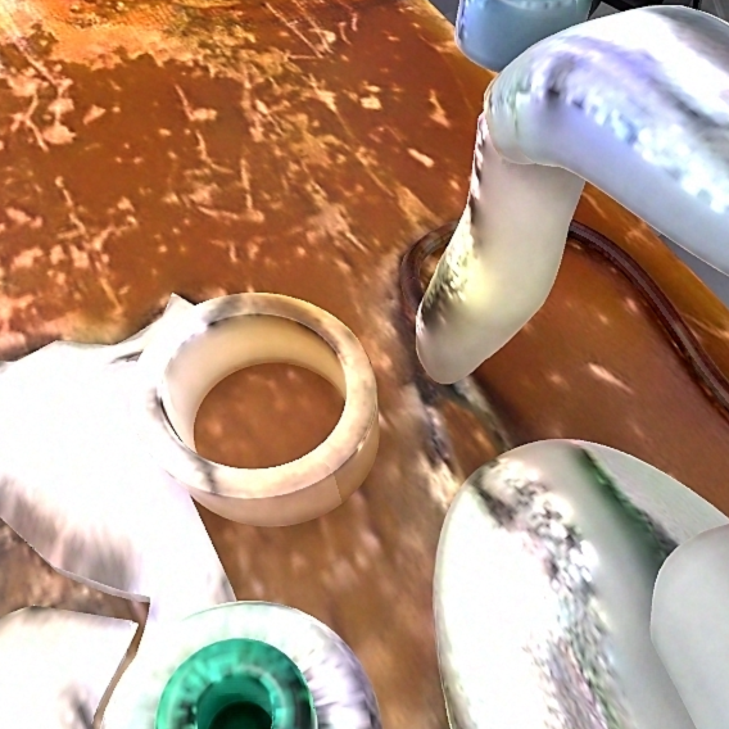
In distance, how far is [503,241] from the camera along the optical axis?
21.5 cm

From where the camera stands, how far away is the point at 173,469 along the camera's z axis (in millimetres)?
241

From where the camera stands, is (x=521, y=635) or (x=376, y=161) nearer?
(x=521, y=635)

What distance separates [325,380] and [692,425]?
5.62 inches

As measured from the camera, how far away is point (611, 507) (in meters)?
0.237

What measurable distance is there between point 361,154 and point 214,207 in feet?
0.252

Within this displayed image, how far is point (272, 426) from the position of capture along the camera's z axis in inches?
11.53

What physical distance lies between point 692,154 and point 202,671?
10.9cm

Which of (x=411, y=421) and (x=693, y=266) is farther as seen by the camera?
(x=693, y=266)

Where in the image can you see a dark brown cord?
[665, 306]

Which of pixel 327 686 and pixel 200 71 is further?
pixel 200 71

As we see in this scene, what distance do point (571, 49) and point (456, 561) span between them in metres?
0.140

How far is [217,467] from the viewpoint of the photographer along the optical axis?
0.242 m

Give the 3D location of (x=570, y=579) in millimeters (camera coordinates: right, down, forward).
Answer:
(56, 59, 221)

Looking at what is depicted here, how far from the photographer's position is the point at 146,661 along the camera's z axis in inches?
4.72

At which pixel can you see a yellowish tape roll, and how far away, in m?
(322, 338), 0.274 m

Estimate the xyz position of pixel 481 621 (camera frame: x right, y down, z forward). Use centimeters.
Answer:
(3.2, 6.9, 21.6)

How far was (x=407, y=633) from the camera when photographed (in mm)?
255

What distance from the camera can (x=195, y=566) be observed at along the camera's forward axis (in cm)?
24.6
